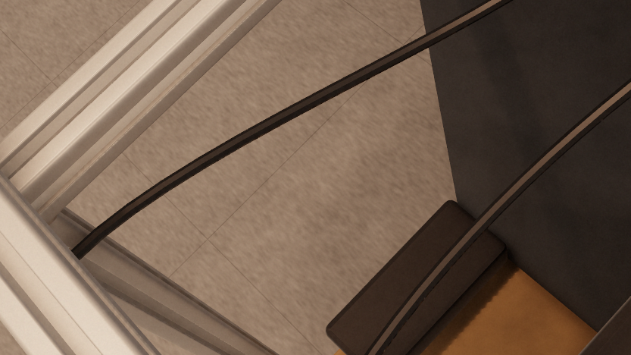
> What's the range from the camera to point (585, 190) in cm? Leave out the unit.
38.4
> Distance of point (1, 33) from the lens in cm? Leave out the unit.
104.0
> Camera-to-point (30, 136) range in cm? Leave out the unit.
23.6
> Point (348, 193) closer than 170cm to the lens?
Yes
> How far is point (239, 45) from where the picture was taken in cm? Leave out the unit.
95.0
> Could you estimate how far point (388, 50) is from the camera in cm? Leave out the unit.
90.1
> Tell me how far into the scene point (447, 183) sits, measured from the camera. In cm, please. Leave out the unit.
82.4
